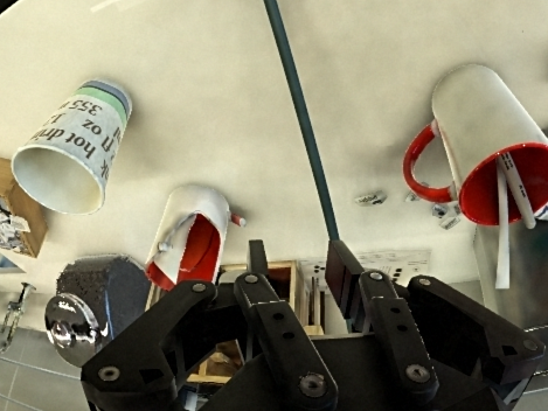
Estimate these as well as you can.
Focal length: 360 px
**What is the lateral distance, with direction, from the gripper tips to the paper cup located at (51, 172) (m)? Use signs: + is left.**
0.20

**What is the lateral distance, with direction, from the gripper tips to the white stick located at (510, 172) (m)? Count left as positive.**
-0.19

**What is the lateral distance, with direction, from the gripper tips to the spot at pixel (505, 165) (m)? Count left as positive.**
-0.18

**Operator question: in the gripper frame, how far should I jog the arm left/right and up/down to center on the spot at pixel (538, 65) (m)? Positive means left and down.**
-0.24, -0.14

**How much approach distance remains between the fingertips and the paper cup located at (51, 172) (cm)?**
15

